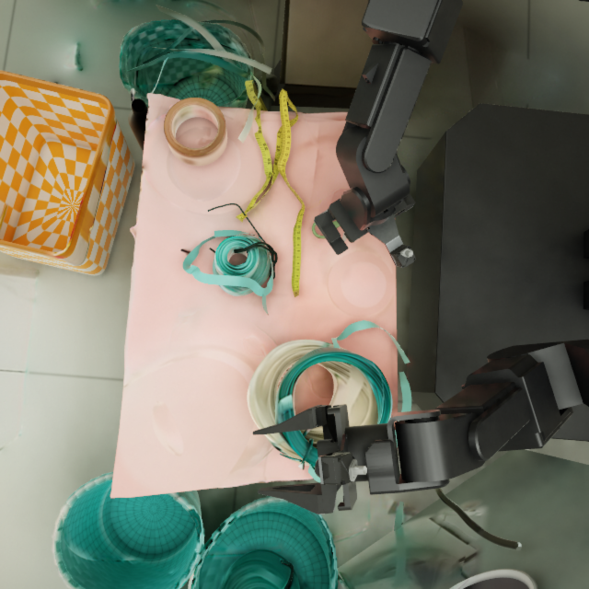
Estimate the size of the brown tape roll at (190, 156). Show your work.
Real size ≈ 11.0 cm
Opposite edges: (195, 97), (195, 165)
Size in the image = 165 - 97 = 68 px
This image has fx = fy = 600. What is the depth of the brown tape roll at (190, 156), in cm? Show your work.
Depth = focal length × real size / size in the image = 600 × 11.0 / 68 = 97.1 cm
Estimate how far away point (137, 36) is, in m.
1.207
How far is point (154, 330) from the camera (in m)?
0.973
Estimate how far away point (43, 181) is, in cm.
130.1
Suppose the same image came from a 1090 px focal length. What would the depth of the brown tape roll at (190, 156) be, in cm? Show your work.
Depth = focal length × real size / size in the image = 1090 × 11.0 / 68 = 176.3 cm
